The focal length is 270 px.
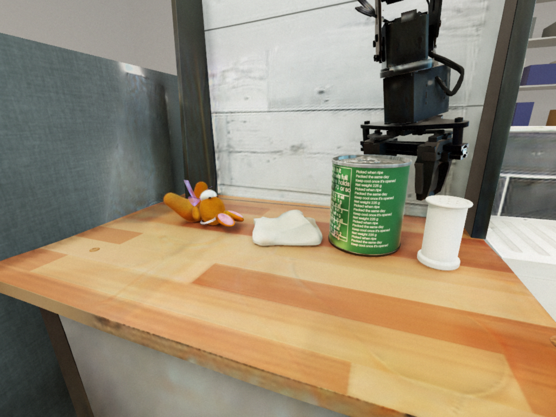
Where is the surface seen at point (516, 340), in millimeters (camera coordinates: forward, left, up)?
(138, -123, -68)

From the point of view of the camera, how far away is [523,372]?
121mm

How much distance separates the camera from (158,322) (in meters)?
0.155

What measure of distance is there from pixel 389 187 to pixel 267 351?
0.145 m

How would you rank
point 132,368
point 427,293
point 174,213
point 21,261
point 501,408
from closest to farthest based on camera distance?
point 501,408 → point 427,293 → point 132,368 → point 21,261 → point 174,213

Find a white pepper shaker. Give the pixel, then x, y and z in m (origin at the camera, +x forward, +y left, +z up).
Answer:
(431, 254), at (0.205, -0.117, -0.035)

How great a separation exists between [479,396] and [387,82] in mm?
218

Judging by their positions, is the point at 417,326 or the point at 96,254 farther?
the point at 96,254

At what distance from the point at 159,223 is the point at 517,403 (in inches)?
12.38

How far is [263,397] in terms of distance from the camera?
156 mm

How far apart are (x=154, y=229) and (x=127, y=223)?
4.3 cm

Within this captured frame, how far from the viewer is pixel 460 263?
21.2 cm

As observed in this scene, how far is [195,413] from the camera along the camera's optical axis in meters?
0.186

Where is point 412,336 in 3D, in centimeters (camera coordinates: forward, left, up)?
(14.2, -7.1, -6.8)

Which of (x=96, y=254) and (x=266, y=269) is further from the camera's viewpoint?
(x=96, y=254)

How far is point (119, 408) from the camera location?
0.225 metres

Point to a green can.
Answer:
[354, 208]

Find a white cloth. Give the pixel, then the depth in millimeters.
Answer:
(286, 223), 286 millimeters

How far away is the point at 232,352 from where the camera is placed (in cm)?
13.4

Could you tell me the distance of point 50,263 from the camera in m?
0.224
